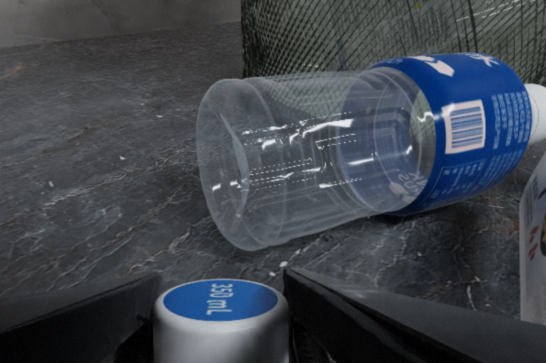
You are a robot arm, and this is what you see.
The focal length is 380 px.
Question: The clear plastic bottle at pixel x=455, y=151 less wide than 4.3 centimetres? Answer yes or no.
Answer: no

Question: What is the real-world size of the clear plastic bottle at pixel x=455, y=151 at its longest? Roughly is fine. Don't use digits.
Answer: thirteen centimetres

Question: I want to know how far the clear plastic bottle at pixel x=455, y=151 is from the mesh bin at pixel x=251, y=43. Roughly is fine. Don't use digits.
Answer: sixteen centimetres

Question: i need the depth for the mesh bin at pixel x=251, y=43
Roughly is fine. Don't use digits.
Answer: twenty-five centimetres

